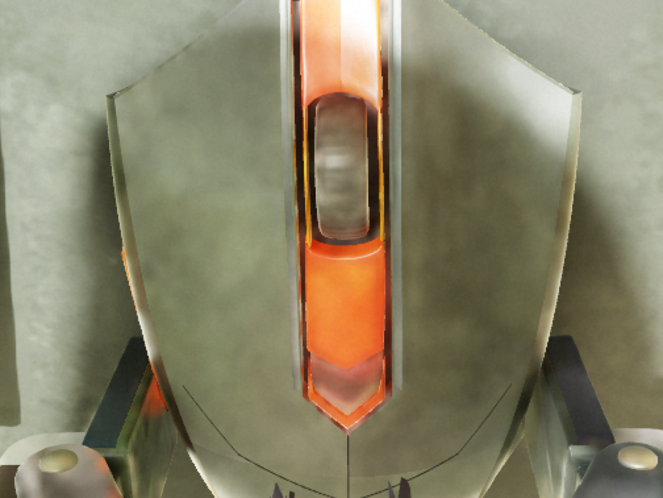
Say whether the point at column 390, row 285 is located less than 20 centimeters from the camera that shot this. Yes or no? Yes
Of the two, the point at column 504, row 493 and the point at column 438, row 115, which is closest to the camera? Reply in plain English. It looks like the point at column 438, row 115 is nearer.
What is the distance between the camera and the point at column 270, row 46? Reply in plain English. It's roughly 13.8 centimeters from the lens.
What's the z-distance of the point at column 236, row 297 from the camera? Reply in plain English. The camera is 14.8 centimeters from the point at column 236, row 297.
